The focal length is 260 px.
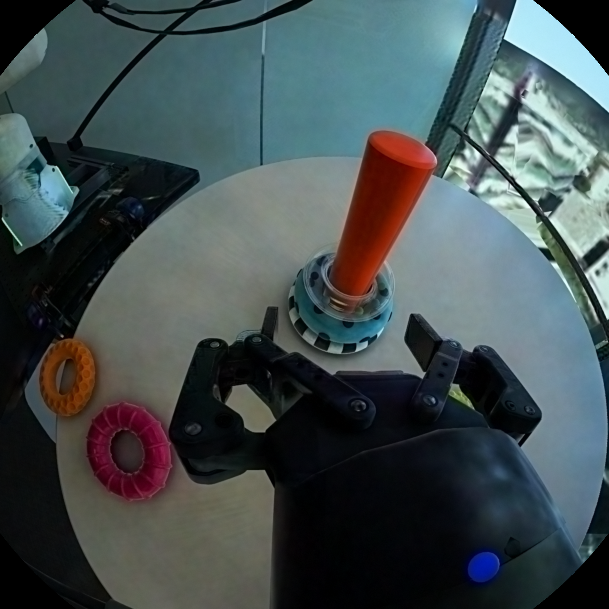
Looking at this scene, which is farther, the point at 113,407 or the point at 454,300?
the point at 454,300

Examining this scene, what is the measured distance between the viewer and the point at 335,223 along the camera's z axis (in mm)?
351

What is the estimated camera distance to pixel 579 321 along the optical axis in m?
0.33

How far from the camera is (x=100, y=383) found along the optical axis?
0.21 metres

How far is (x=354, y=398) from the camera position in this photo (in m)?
0.08

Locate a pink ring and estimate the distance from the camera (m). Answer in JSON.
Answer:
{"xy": [142, 425], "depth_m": 0.181}

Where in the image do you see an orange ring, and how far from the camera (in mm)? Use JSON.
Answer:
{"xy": [47, 379], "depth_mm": 183}

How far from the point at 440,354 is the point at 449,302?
243 mm

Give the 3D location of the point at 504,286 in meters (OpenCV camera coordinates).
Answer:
(0.323, -0.029, 0.338)

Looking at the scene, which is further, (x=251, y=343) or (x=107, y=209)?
(x=107, y=209)

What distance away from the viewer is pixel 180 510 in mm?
169

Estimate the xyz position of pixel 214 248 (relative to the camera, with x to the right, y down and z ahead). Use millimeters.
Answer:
(-113, -70, 310)

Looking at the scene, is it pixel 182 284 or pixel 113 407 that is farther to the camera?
pixel 182 284

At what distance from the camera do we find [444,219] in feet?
1.29

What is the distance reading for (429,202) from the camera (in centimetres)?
41.2

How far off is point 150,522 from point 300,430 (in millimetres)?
234

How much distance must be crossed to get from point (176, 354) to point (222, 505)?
0.504 ft

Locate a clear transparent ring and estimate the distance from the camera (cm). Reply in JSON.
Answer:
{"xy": [374, 306], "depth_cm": 20.7}

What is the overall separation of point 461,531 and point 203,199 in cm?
42.2

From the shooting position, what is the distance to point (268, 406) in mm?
111

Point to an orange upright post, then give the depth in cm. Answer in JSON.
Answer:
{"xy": [376, 225], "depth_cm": 14.8}
